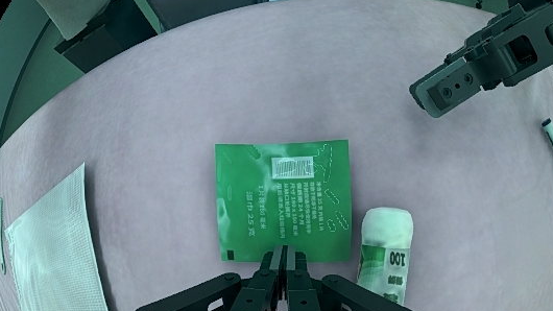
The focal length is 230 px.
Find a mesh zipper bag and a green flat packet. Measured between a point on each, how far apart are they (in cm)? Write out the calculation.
Mesh zipper bag: pixel (64, 262), depth: about 16.8 cm
Green flat packet: pixel (311, 217), depth: about 16.0 cm
Difference in the image plane: about 30.0 cm
Depth difference = 16.8 - 16.0 = 0.8 cm
Distance = sqrt(difference in the image plane^2 + depth difference^2) = sqrt(30.0^2 + 0.8^2) = 30.0 cm
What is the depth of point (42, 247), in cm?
17.4
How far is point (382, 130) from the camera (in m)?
0.187
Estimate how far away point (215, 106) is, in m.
0.198
